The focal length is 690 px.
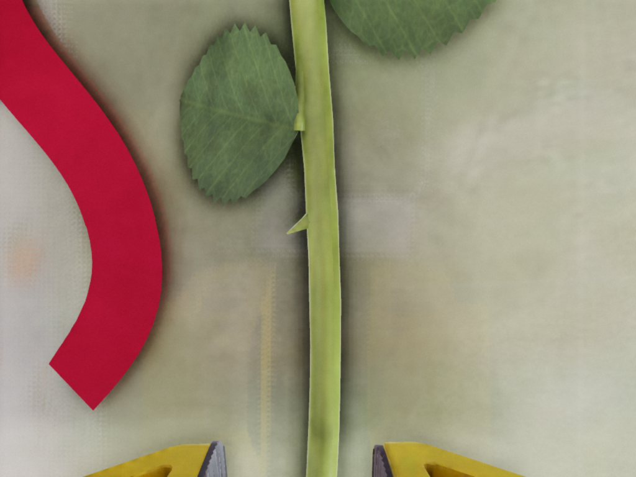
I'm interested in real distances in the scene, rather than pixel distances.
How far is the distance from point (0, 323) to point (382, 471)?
0.209ft

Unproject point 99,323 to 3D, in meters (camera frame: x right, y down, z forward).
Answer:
(-0.034, 0.013, 0.107)

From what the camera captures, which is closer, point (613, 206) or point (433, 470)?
point (433, 470)

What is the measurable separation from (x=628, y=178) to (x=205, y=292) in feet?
0.216

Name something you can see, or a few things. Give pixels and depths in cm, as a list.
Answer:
- red ribbon (72, 142): 10.2 cm
- rose (224, 105): 9.8 cm

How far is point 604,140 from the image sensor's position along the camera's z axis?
10.3 cm

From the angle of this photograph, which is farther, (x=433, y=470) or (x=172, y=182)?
(x=172, y=182)

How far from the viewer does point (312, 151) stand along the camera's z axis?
9.6 cm

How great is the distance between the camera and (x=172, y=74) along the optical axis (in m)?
0.102

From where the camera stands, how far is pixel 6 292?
0.108 metres

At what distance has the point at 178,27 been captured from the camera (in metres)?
0.101

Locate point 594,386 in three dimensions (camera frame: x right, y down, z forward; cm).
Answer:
(4.3, 2.3, 10.8)

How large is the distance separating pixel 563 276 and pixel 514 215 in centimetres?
1.2

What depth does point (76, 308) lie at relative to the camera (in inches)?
4.25

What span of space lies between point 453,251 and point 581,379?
2.9 centimetres

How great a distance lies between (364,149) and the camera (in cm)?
10.3

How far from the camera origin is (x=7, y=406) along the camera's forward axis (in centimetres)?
11.0
